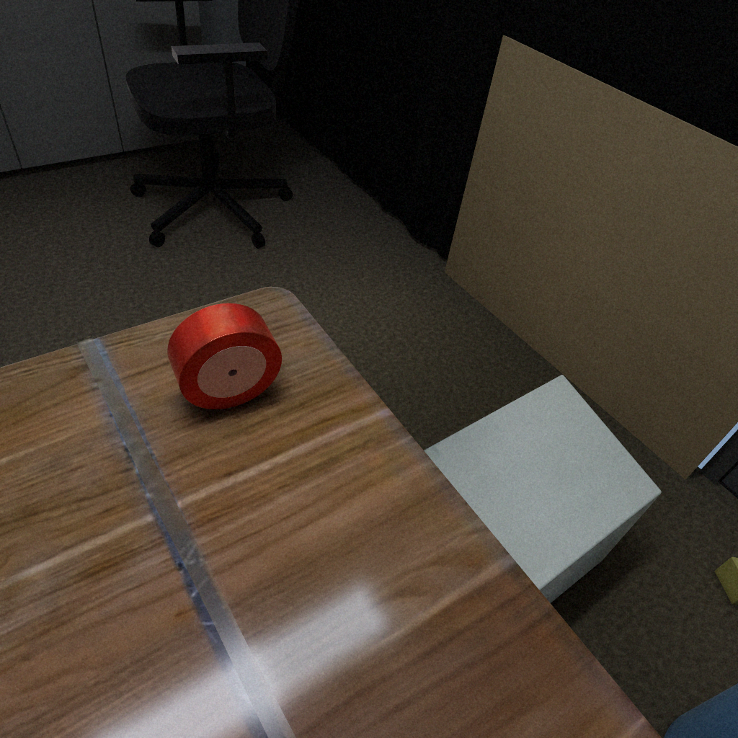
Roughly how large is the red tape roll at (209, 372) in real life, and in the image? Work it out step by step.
True size: about 8.8 cm
Edges: (176, 379), (270, 332)
Size in the image = sqrt((270 - 176)^2 + (379 - 332)^2) = 105 px
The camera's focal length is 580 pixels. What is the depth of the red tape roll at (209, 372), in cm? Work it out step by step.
Distance = focal length * true size / size in the image = 580 * 8.8 / 105 = 48.6 cm
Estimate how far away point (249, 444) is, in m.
0.509
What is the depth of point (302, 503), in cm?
47.4
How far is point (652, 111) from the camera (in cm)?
135.2
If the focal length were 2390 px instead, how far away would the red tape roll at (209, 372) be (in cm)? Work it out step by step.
Distance = focal length * true size / size in the image = 2390 * 8.8 / 105 = 200.3 cm
